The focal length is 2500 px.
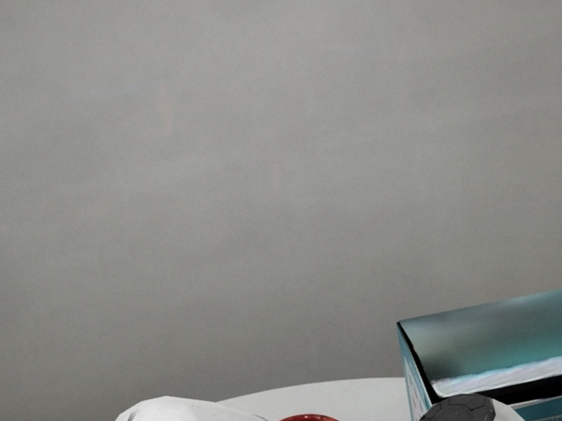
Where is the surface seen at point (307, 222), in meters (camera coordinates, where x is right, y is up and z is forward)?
(0.028, -0.013, 2.722)

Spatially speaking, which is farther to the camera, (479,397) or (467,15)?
(467,15)

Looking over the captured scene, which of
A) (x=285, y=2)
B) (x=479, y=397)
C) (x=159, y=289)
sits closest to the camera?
(x=479, y=397)

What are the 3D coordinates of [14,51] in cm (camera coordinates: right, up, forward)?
(-27.1, 16.2, 255.4)

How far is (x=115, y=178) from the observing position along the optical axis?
265.5 cm

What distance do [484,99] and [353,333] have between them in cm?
32.3

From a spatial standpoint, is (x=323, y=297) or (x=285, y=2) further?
(x=323, y=297)

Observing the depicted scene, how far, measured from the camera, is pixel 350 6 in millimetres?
2586

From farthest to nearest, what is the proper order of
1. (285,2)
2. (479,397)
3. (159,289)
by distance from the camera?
1. (159,289)
2. (285,2)
3. (479,397)

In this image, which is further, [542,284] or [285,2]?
[542,284]

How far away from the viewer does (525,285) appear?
2814mm

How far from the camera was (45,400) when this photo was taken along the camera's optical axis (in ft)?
9.177

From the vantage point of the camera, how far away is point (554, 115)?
2698mm

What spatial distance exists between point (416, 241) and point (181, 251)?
26.1cm

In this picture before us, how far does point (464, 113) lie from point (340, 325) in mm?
295

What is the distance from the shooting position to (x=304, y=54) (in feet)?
8.558

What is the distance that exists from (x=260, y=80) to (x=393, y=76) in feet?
0.469

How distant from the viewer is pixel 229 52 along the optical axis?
2.594 m

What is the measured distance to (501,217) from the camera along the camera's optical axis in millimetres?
2759

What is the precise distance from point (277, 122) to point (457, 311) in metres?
0.365

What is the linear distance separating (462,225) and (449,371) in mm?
514

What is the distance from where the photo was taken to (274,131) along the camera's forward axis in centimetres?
265.4

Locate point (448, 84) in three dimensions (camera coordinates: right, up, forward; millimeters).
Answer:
(178, 134, 2655)
